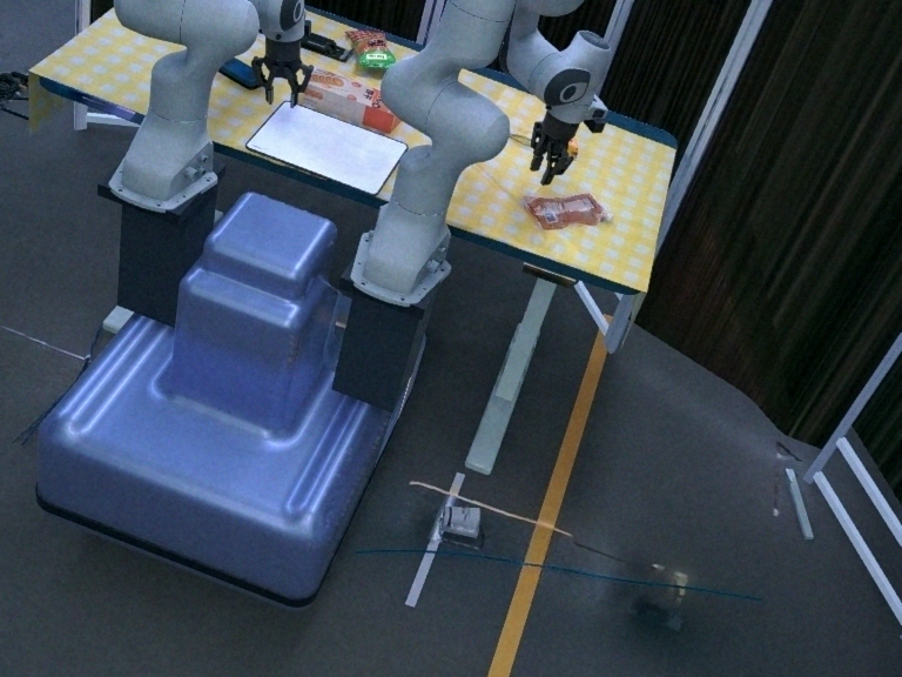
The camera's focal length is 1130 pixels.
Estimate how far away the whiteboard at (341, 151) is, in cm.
248.1
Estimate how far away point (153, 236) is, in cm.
227.9
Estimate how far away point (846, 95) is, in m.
2.590
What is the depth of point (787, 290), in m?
2.903
